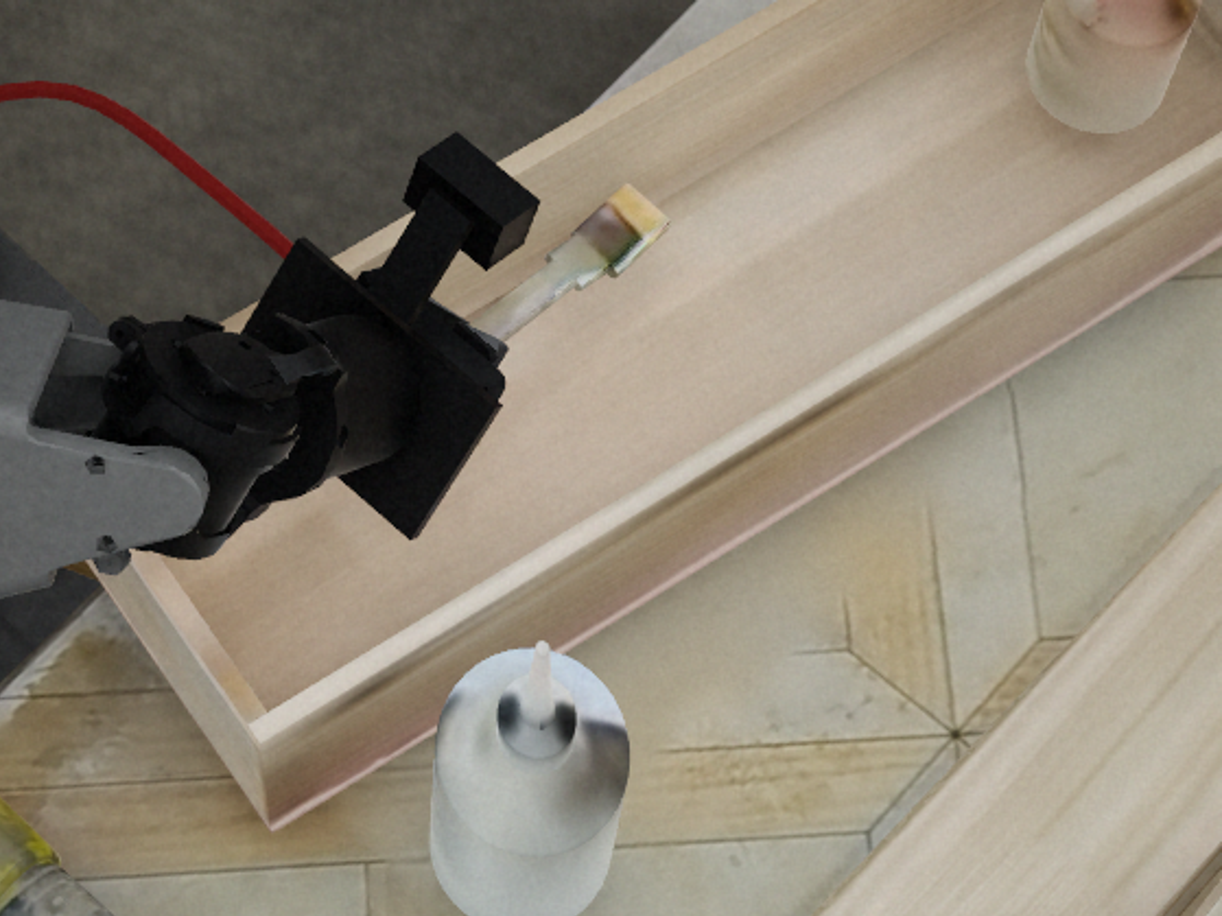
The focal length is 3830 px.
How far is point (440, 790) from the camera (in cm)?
140.7
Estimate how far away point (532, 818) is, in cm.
139.0
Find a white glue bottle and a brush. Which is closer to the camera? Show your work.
White glue bottle: at (523, 847), depth: about 139.5 cm
Brush: at (597, 248), depth: about 155.4 cm
Compare the depths: 139.5 < 155.4
Answer: white glue bottle
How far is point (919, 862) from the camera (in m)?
1.448
